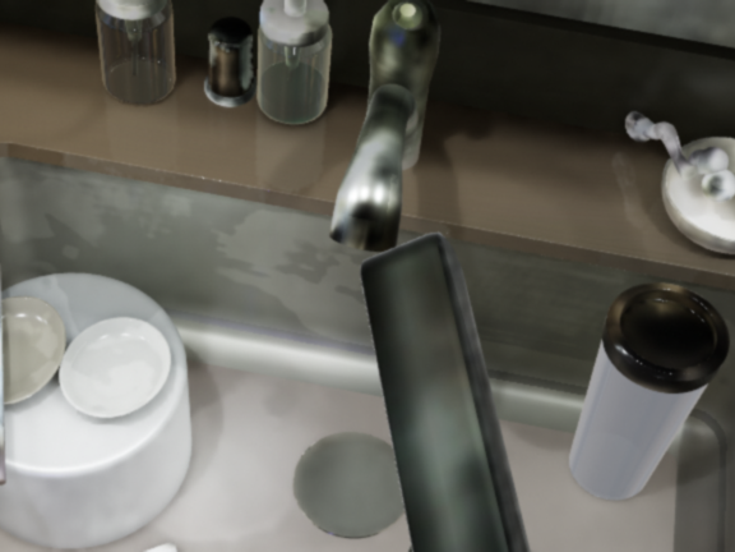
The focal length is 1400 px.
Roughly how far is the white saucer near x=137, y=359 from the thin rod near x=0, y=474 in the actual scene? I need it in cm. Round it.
16
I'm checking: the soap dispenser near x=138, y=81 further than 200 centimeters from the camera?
no
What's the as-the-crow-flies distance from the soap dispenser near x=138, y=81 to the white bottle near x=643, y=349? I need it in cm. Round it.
49
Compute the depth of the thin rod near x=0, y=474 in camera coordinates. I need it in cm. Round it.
108
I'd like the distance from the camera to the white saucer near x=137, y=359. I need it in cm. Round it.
118
